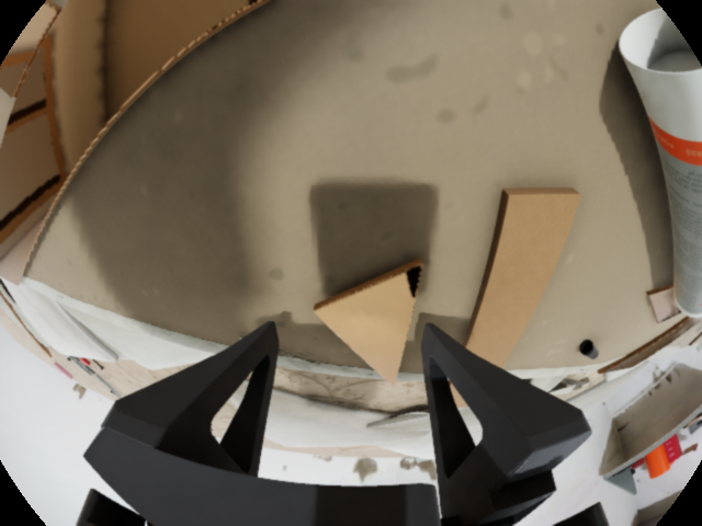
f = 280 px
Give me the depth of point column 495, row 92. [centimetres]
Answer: Around 7 centimetres.
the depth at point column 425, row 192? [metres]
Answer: Estimated at 0.09 metres.
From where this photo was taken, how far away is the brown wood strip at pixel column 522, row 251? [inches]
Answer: Somewhere near 4 inches.
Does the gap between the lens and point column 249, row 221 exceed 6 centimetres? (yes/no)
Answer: yes
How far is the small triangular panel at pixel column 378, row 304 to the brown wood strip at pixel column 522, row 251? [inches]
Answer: 3 inches
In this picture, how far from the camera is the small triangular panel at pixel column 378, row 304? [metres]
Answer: That's 0.12 metres.
